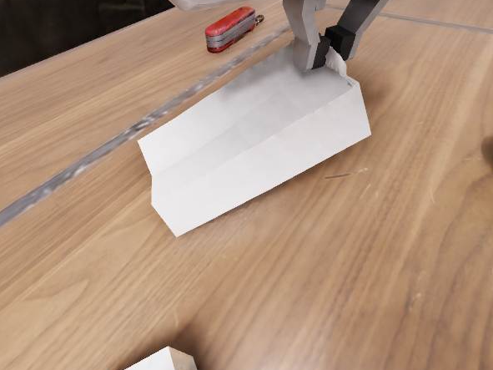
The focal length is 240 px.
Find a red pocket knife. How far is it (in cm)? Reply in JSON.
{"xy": [246, 17], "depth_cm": 36.5}
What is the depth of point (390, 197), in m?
0.184
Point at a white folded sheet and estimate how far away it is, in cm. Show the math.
Location: (294, 107)
Edge pixels: (151, 184), (350, 77)
Size in the image = √((350 - 151)² + (184 - 77)²) = 226 px
True size ≈ 15.0 cm
Distance from the camera = focal length × true size / size in the image = 240 × 15.0 / 226 = 15.9 cm
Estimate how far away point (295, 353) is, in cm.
12.8
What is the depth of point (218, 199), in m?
0.166
